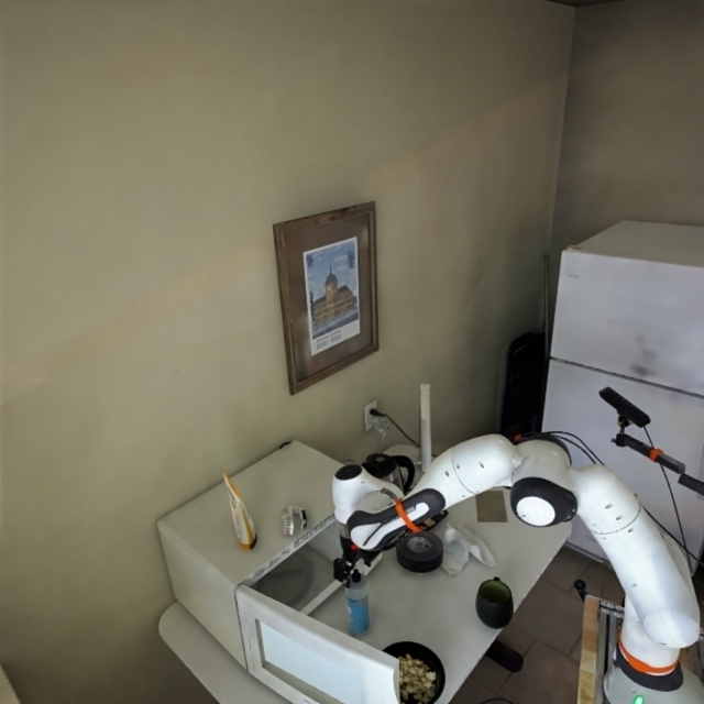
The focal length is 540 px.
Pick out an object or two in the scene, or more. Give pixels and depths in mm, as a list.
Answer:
- white napkin (466, 541): 1731 mm
- black bowl (433, 664): 1390 mm
- dark tape roll (411, 558): 1692 mm
- dark green mug (497, 602): 1571 mm
- blue bottle (354, 604): 1475 mm
- flat brown rectangle (494, 502): 1999 mm

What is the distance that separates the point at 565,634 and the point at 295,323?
179.8 cm

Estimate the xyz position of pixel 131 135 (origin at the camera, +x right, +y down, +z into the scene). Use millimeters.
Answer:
(-500, -490, 1228)

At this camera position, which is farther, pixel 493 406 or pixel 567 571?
pixel 493 406

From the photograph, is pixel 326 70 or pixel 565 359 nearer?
pixel 326 70

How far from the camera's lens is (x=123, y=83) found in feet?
3.90

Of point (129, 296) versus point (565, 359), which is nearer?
point (129, 296)

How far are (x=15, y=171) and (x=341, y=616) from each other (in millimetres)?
1394

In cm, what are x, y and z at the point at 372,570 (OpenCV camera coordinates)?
(6.5, 69.9, 173.4)

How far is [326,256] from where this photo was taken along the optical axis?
70.49 inches

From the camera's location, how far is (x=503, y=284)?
2.83 meters

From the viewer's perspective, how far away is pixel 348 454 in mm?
2163

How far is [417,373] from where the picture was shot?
240.8 centimetres

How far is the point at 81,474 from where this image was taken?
1338 mm

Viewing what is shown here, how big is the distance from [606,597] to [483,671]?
719 millimetres

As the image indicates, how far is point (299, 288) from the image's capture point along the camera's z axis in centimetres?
173.6

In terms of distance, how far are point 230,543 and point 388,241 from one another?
118.6 centimetres

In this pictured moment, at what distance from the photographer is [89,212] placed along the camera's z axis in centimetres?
120.1
